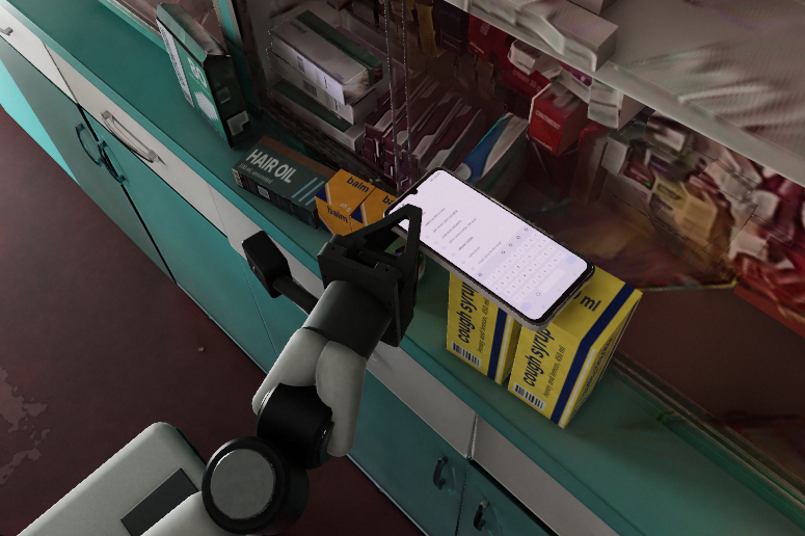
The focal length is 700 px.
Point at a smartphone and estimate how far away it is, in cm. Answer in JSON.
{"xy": [537, 296], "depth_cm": 53.4}
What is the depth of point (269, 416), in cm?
51.3
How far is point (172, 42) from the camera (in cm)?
88.3
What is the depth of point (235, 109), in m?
0.899
